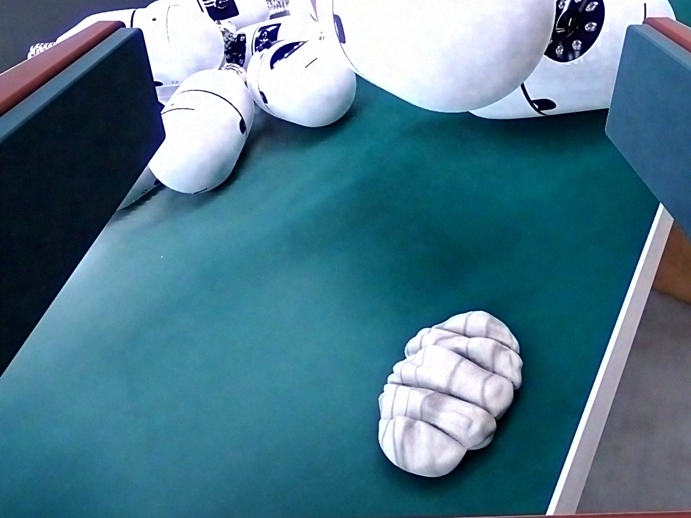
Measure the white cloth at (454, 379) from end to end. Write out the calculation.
Actual span ≈ 5.6 cm
Endpoints: (407, 471), (489, 314)
Apparent span = √((489 - 407)² + (471 - 314)²) = 177 px
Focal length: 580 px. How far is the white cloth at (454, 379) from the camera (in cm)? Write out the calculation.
Distance from the camera = focal length · actual span / apparent span = 580 · 5.6 / 177 = 18.4 cm
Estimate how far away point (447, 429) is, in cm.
16.8
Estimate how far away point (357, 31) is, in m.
0.19
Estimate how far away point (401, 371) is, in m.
0.19
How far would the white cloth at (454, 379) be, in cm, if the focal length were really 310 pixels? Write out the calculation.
Distance from the camera = focal length · actual span / apparent span = 310 · 5.6 / 177 = 9.8 cm
